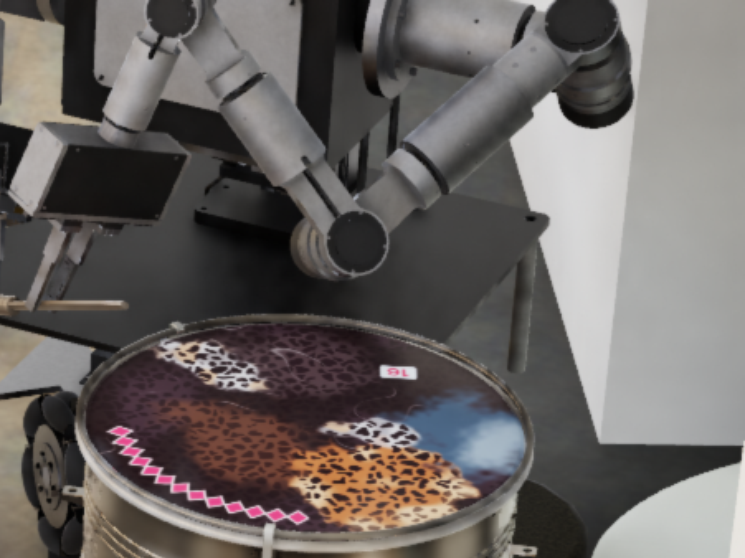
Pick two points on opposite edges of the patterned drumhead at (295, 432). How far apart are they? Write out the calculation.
Physical size ≈ 41.5 cm
Endpoints: (76, 417), (533, 449)
Size in the image = √((533 − 76)² + (449 − 417)²) = 458 px
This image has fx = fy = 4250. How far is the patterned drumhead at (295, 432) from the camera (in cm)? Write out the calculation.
Distance from the camera = focal length × physical size / size in the image = 4250 × 41.5 / 458 = 385.1 cm
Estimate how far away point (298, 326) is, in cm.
404.0
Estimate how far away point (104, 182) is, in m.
3.896
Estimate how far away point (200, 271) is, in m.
4.401
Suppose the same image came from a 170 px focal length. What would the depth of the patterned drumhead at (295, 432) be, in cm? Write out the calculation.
Distance from the camera = focal length × physical size / size in the image = 170 × 41.5 / 458 = 15.4 cm
